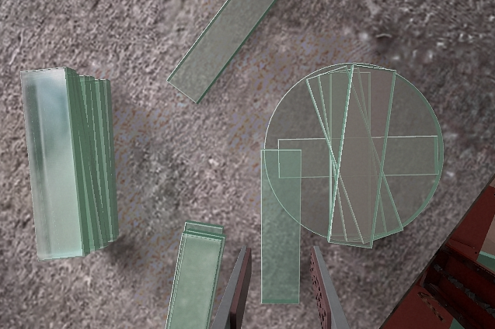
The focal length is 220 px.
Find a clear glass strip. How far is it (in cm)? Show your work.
Position in the image: (280, 258)
Edges: (281, 148), (281, 303)
Span in the image = 303 − 148 = 155 px
Actual span ≈ 12.1 cm
Distance from the camera = focal length × actual span / span in the image = 220 × 12.1 / 155 = 17.2 cm
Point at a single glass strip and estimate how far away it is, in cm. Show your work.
Position in the image: (206, 59)
Edges: (212, 19), (244, 43)
Span in the image = √((244 − 212)² + (43 − 19)²) = 40 px
Actual span ≈ 3.0 cm
Distance from the camera = focal length × actual span / span in the image = 220 × 3.0 / 40 = 16.5 cm
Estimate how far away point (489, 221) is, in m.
0.686
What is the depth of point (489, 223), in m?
0.686
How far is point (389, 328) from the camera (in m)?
0.686
